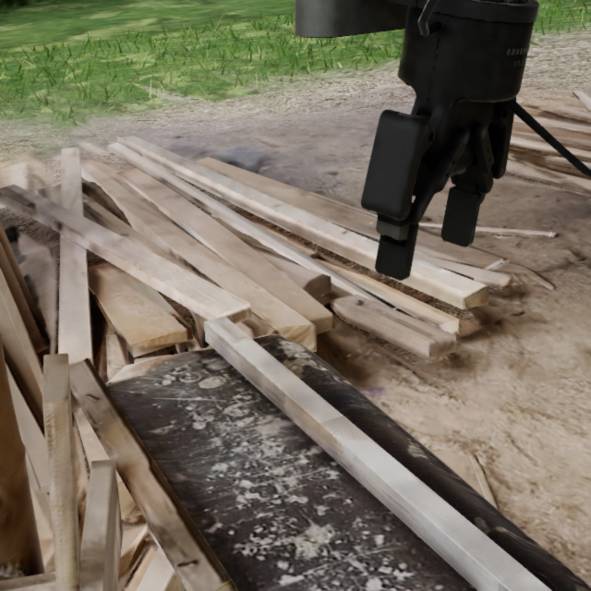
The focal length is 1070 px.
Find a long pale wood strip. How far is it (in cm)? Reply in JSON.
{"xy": [355, 250], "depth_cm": 264.2}
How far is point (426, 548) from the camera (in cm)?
77.2
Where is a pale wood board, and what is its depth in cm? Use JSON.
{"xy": [107, 241], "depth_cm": 247.2}
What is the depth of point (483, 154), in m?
0.682
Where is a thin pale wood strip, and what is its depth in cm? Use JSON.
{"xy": [447, 539], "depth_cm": 75.0}
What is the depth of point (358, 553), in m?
0.769
